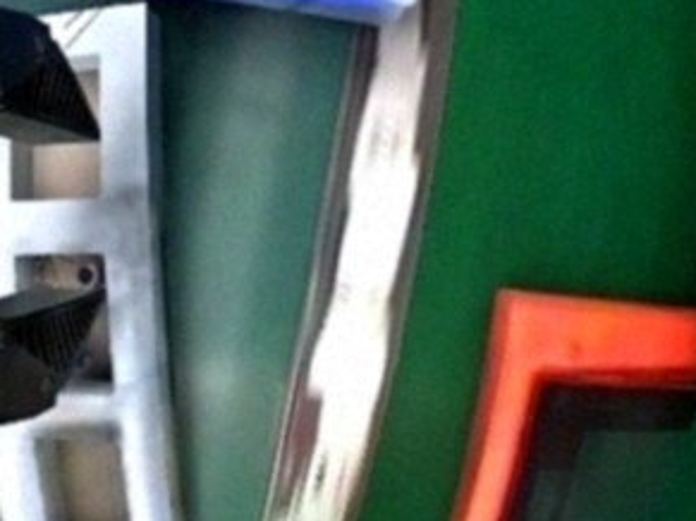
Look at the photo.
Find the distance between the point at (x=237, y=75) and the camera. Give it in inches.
Its depth is about 9.7in.
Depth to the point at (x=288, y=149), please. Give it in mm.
250mm.
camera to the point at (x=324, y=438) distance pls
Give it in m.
It's about 0.262m away.
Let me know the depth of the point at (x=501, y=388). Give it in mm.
It's 242mm away.
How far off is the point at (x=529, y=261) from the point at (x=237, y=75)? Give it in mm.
About 153mm, straight-line.
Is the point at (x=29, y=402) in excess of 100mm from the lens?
yes
